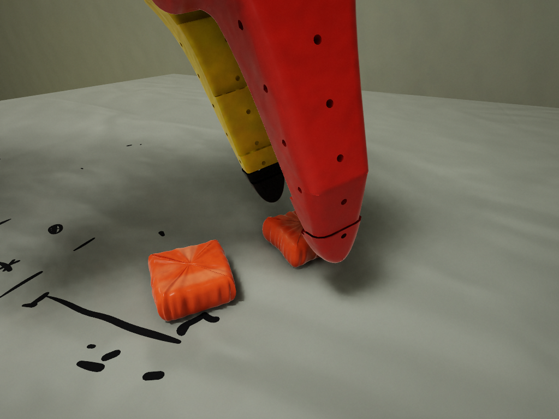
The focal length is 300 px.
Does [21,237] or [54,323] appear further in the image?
[21,237]

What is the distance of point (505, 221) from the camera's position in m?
0.122

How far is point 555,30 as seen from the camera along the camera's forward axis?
1.160 feet

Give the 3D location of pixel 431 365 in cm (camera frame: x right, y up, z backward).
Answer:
(3.5, -3.6, -6.8)

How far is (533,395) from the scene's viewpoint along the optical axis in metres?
0.063

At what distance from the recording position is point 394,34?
1.356ft

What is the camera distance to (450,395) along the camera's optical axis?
62mm

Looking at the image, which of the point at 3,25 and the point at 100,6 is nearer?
the point at 100,6

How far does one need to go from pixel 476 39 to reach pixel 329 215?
460 mm

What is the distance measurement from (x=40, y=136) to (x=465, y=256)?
0.251 m

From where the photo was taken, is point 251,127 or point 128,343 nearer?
point 128,343

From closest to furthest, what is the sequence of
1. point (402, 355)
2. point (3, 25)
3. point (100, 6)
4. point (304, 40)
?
point (304, 40), point (402, 355), point (100, 6), point (3, 25)

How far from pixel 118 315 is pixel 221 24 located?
2.85 inches

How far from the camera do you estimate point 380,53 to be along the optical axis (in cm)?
43.0

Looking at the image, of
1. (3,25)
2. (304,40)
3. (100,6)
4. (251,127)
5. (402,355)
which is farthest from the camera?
(3,25)

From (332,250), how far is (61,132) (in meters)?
0.222

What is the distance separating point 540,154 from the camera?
19.4cm

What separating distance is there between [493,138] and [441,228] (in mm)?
156

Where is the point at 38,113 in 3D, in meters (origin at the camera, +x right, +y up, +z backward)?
(-0.201, 0.081, -0.249)

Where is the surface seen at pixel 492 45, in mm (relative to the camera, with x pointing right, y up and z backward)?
(271, 210, -381)

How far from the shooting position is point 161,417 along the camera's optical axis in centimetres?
5.8

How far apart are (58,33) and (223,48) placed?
77.4 centimetres

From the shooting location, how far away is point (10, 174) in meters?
0.147
